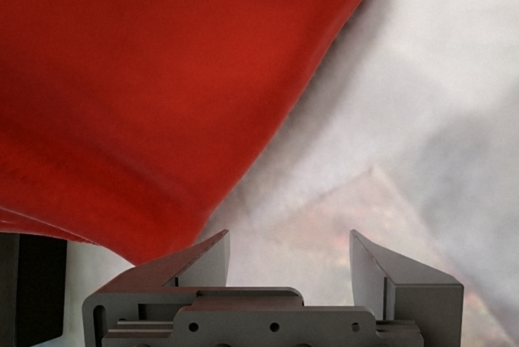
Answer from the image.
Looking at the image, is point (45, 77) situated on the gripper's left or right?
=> left
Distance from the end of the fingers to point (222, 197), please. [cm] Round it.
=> 15
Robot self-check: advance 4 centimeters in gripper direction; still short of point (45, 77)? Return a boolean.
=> False
